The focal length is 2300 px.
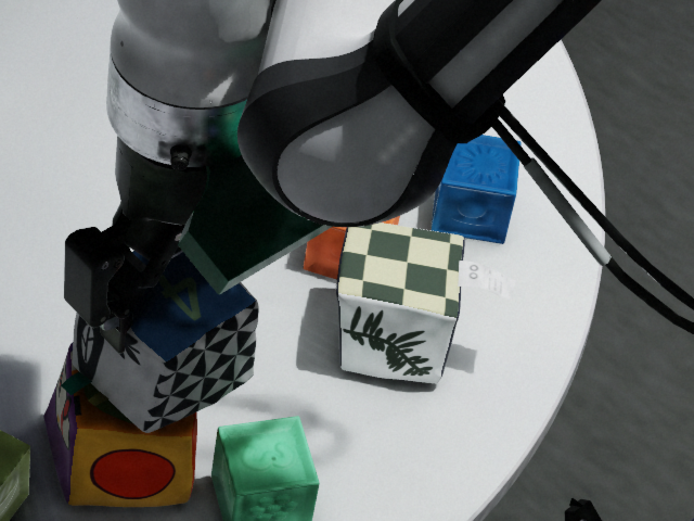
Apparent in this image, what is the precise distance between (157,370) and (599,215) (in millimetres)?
339

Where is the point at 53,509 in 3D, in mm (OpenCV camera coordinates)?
(-186, 158, 1462)

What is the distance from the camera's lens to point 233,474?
4.696 ft

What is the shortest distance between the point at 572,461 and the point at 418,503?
995mm

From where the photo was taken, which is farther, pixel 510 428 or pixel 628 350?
pixel 628 350

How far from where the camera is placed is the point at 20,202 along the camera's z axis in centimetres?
162.9

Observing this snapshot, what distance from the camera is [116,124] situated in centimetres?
123.1

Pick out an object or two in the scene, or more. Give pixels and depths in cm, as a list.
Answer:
- mint green cube (269, 457): 144.6 cm

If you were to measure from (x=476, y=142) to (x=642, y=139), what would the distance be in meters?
1.191

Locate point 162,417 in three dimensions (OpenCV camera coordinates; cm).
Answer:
(-11.1, 9.4, 138.7)

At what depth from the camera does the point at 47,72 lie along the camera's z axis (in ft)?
5.632

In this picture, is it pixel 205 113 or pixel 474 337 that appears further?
pixel 474 337

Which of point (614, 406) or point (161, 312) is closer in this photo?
point (161, 312)

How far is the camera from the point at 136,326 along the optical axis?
1.346 metres

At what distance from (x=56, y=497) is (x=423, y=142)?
1.606ft

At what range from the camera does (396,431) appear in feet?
5.043

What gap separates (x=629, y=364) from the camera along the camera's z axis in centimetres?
257.5

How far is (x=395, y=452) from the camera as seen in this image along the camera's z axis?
1526mm
